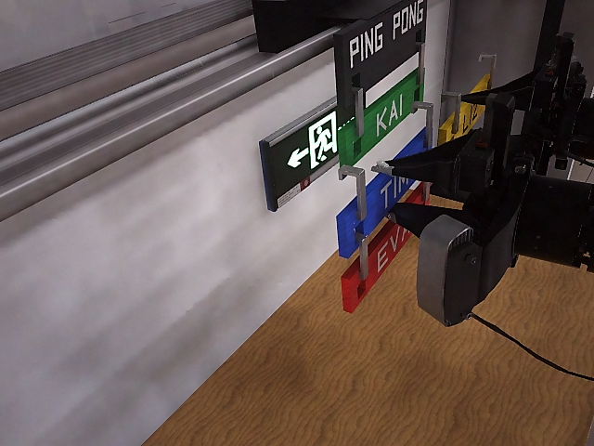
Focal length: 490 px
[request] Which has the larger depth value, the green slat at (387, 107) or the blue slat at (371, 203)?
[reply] The green slat
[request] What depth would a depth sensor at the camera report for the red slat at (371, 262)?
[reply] ~0.397 m
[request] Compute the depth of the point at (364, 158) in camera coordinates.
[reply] ~1.345 m
